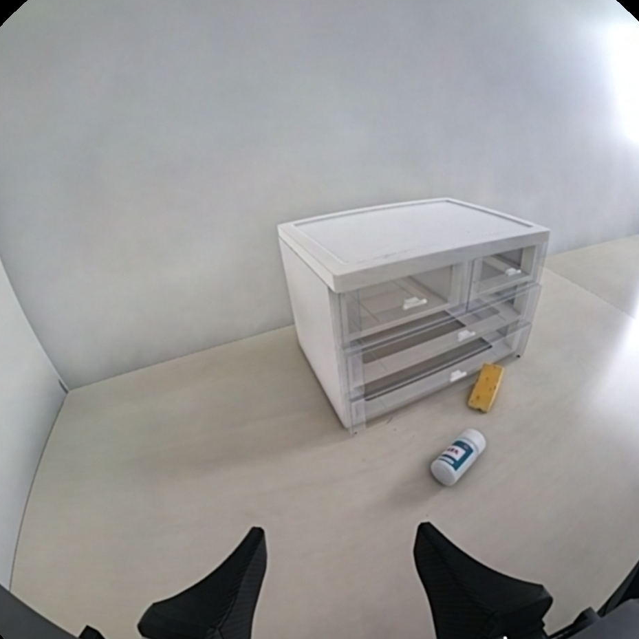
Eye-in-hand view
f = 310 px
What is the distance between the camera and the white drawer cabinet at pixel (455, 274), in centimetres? The depth is 33 cm.
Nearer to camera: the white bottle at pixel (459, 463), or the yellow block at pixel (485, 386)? The white bottle.
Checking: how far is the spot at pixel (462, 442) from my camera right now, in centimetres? About 31 cm.
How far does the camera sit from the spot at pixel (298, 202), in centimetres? Roughly 54 cm from the viewpoint.
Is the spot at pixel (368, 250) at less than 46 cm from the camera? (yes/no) yes
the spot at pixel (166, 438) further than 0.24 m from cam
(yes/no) yes
